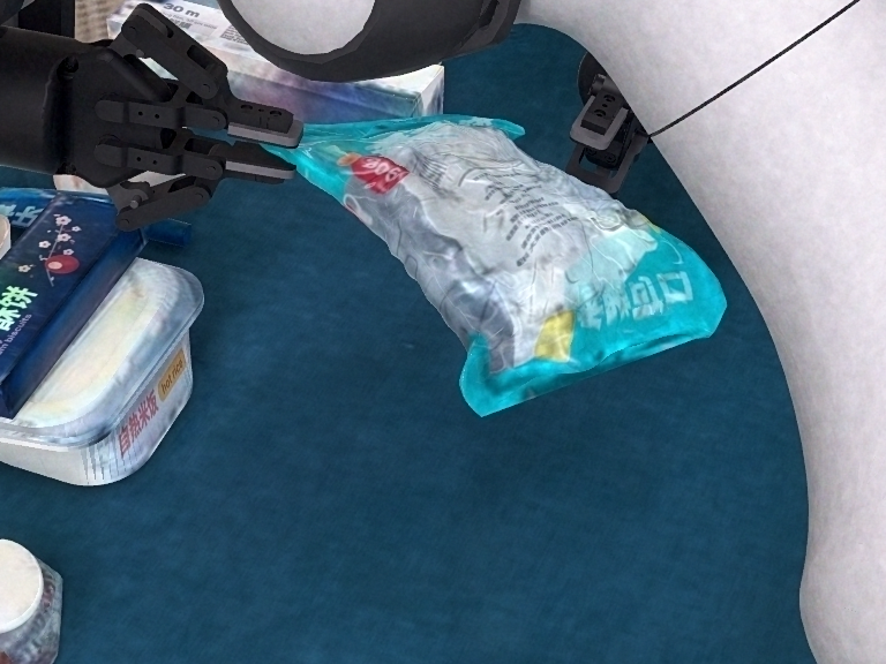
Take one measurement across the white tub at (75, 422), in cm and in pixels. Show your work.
Real span ≈ 15.6 cm
Opposite edges: (43, 474), (201, 288)
Span in the image = √((201 − 43)² + (474 − 288)²) = 244 px
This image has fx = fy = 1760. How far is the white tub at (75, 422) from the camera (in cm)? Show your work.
Depth = focal length × real span ÷ span in the image = 1760 × 15.6 ÷ 244 = 112.5 cm
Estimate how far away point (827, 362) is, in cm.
61.5
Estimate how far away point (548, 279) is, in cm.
89.9
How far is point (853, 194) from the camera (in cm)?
59.6
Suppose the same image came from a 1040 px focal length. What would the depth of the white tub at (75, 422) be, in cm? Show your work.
Depth = focal length × real span ÷ span in the image = 1040 × 15.6 ÷ 244 = 66.5 cm
